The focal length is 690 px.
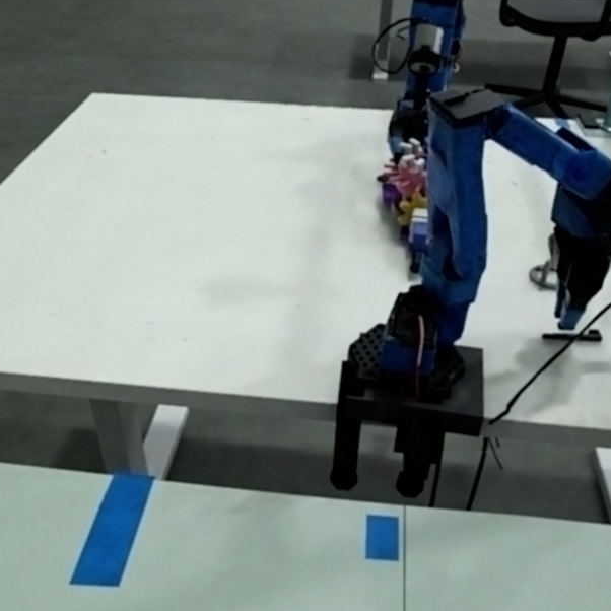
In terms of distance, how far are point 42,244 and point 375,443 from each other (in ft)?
3.17

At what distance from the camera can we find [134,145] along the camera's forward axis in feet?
3.63

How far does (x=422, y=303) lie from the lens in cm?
62.2

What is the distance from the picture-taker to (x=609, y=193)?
0.59 m

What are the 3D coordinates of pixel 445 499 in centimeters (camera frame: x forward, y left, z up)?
(146.1, -30.1, -42.0)

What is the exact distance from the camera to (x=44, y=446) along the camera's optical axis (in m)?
1.56

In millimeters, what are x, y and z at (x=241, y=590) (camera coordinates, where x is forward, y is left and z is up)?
(480, 46, -205)

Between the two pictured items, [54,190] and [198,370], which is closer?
[198,370]

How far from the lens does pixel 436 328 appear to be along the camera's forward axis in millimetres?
604

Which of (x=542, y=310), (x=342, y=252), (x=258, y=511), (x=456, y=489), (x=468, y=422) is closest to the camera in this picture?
(x=258, y=511)

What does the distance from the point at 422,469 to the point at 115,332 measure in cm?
34.6

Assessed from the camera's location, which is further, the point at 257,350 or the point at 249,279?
the point at 249,279

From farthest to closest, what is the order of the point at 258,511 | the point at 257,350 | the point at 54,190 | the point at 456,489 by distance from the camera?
1. the point at 456,489
2. the point at 54,190
3. the point at 257,350
4. the point at 258,511

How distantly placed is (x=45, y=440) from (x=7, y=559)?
1.15 m

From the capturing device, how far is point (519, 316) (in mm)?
757

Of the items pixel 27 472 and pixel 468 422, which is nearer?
pixel 27 472

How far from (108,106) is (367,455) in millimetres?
912

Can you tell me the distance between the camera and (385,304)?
2.524ft

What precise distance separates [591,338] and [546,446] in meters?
0.96

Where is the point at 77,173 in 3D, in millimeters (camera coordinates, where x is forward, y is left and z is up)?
(1025, 337, 194)

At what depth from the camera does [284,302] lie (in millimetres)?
768

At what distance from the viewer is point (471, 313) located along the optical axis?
2.494ft

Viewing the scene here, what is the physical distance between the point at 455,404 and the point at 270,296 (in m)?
0.26
